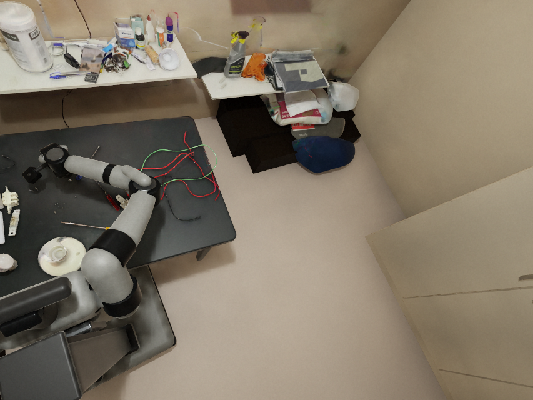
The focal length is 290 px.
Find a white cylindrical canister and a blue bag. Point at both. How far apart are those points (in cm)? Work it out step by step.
White cylindrical canister: at (22, 47), depth ≈ 107.9 cm
Blue bag: at (308, 155), depth ≈ 215.0 cm
Offset across the image ≈ 123.8 cm
Depth offset = 215.0 - 107.9 = 107.1 cm
Straight-line distance = sqrt(offset across the image^2 + depth offset^2) = sqrt(123.8^2 + 107.1^2) = 163.7 cm
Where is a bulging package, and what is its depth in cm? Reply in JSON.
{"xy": [280, 112], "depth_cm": 204.6}
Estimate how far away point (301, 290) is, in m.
2.02
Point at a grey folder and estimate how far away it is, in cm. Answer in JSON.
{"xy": [292, 74], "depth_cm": 185.0}
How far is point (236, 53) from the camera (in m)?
1.58
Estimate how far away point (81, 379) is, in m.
0.58
